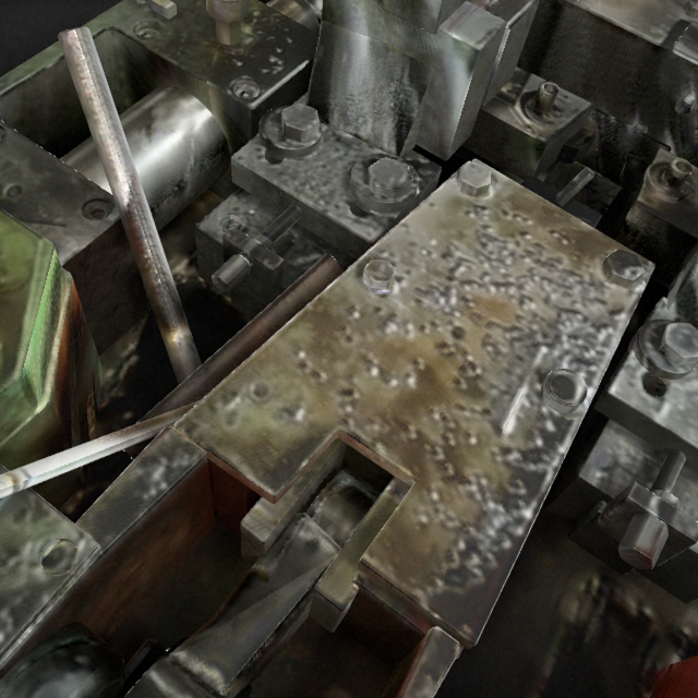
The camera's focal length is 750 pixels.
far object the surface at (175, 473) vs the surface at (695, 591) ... the surface at (695, 591)
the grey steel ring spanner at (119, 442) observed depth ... 37.2 centimeters
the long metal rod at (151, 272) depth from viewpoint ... 42.4 centimeters
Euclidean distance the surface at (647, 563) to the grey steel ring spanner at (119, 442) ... 27.1 centimeters
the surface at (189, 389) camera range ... 43.5 centimeters
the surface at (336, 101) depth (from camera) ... 49.4 centimeters
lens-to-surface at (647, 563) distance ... 37.7 centimeters
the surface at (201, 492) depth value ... 38.2 centimeters
